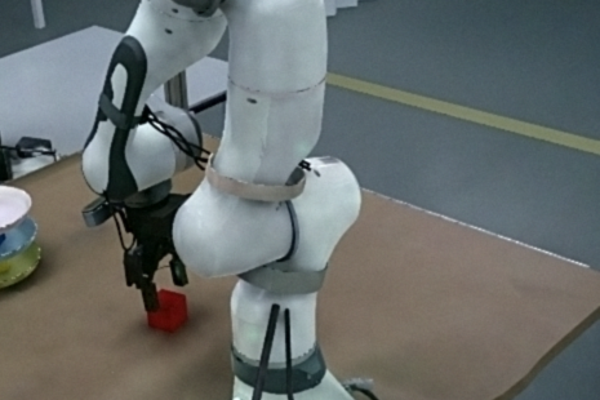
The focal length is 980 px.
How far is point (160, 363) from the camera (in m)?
1.574
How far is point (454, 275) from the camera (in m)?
1.720
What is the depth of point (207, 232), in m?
1.146
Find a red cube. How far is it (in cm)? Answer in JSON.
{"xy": [172, 309], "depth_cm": 161.6}
